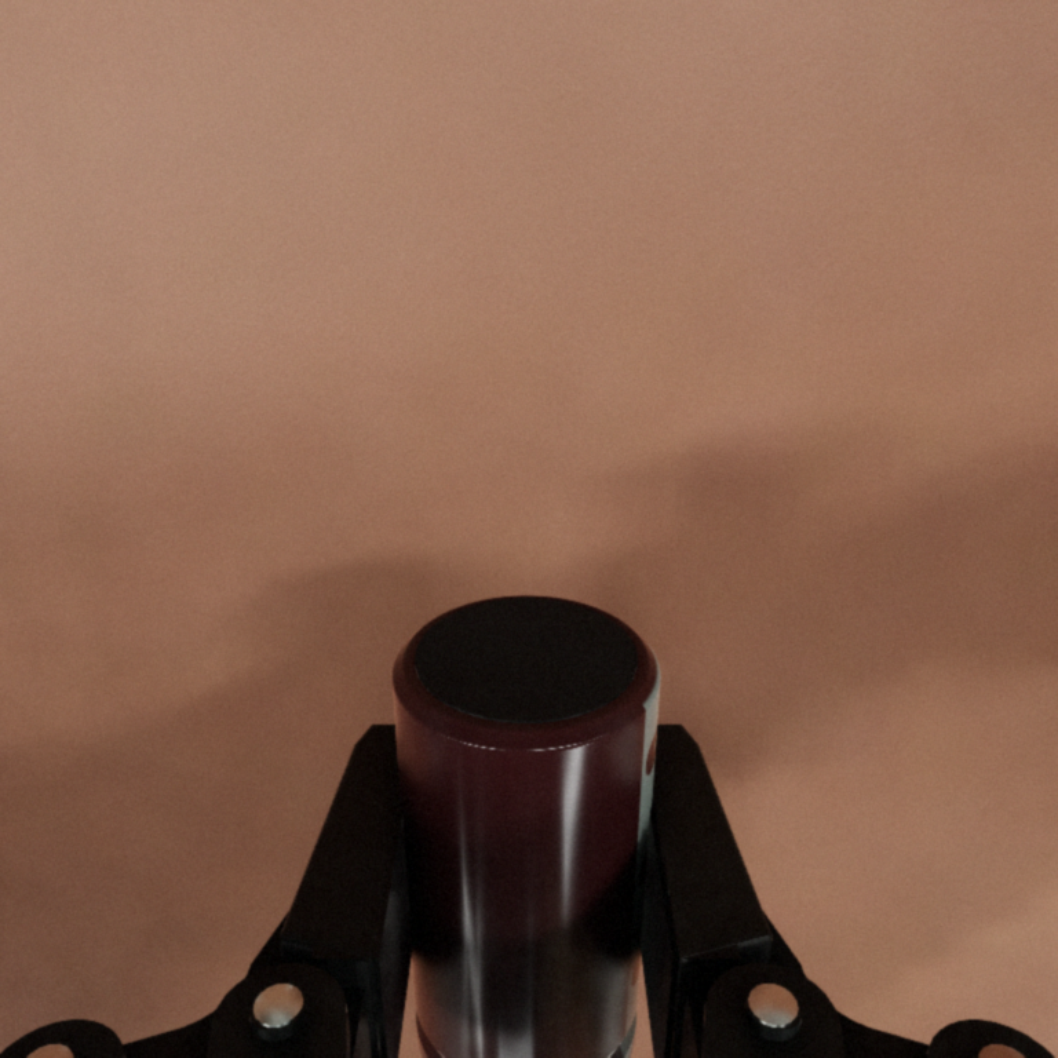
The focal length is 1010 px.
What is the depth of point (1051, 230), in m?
0.14
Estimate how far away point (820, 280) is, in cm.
14.4
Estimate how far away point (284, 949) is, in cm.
10.0
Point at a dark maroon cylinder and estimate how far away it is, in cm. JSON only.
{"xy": [513, 969], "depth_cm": 11.3}
